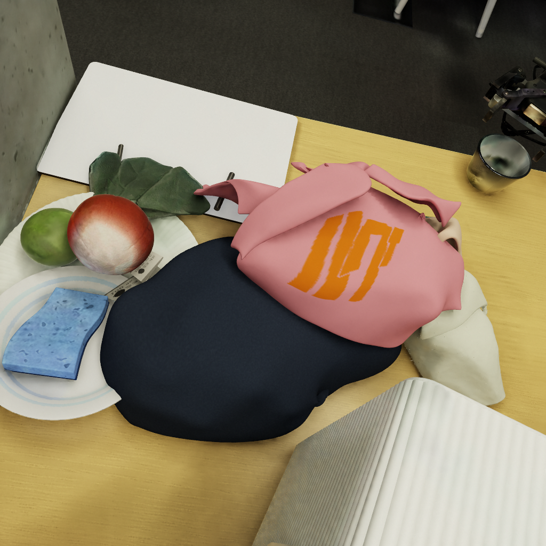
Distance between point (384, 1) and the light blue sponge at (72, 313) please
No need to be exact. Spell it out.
Two hundred sixteen centimetres.

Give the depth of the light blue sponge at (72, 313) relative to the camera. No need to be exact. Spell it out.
Forty-eight centimetres.

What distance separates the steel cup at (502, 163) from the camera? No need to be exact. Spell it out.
Seventy centimetres.

